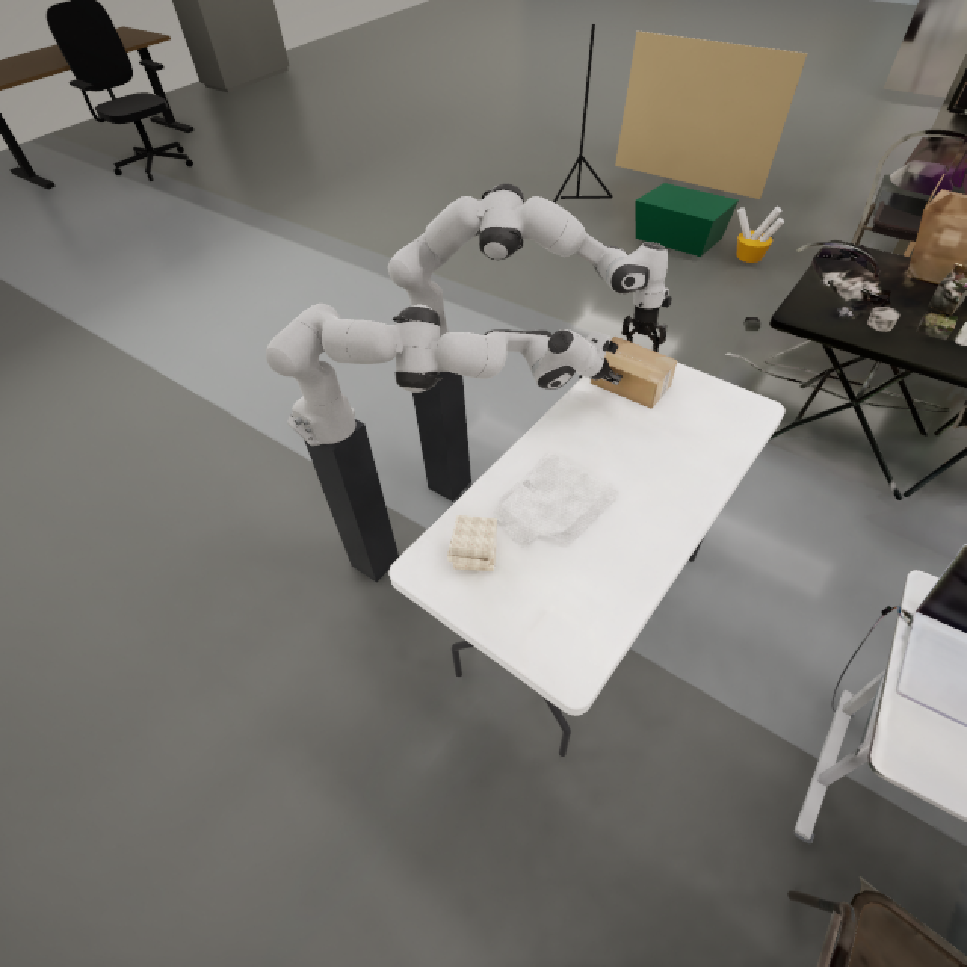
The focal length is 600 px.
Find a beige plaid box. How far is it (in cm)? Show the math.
Position in the image: (472, 543)
Edges: (453, 534), (495, 538)
Apparent span = √((495 − 453)² + (538 − 534)²) = 42 px
Physical span ≈ 10.5 cm
Distance from the camera = focal length × physical span ÷ apparent span = 600 × 10.5 ÷ 42 = 150.0 cm
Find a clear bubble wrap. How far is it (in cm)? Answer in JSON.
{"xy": [529, 509], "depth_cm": 162.9}
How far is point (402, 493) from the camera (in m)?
2.700
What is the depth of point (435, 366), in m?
1.513
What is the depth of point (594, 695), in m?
1.304
